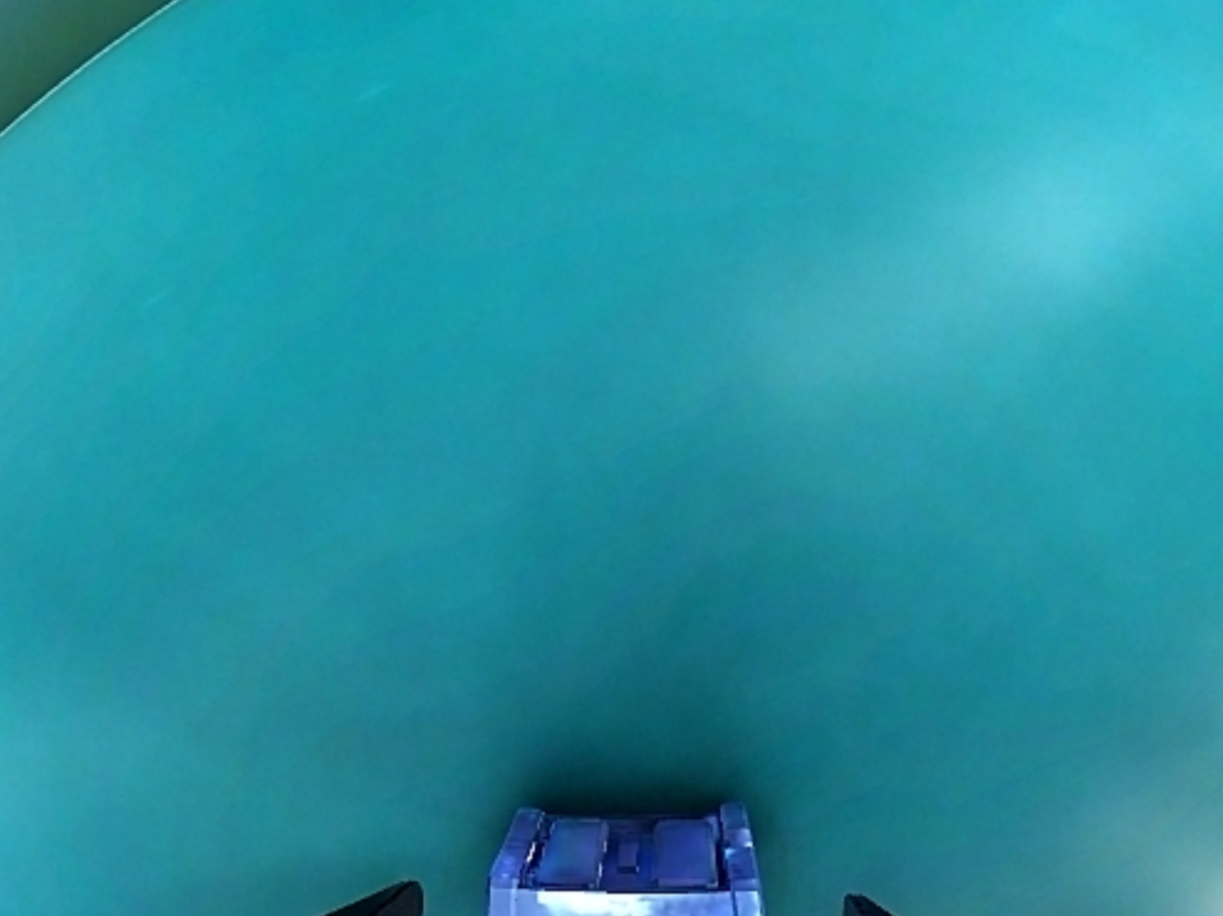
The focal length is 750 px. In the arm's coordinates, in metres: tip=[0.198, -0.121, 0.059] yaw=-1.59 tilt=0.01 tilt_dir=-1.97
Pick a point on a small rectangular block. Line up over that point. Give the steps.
Small rectangular block: pixel (677, 840)
Going straight down, the gripper lands at: (636, 848)
Error right in the picture ≈ 0.008 m
Error up in the picture ≈ 0.006 m
Picture right, in the arm's axes = (cos(yaw), sin(yaw)) = (cos(-1.59), sin(-1.59)) = (-0.019, -1.000)
Picture up, in the arm's axes = (-sin(yaw), cos(yaw)) = (1.000, -0.019)
Move = error right * picture right + error up * picture up = 0.008 * (-0.019, -1.000) + 0.006 * (1.000, -0.019) = (0.006, -0.008) m
Target = tip + move = (0.198, -0.121) + (0.006, -0.008) = (0.204, -0.129) m
Length of the move = sqrt(0.006^2 + (-0.008)^2) = 0.010 m
Already lined up (within 0.02 m)? 0.010 < 0.02, so yes
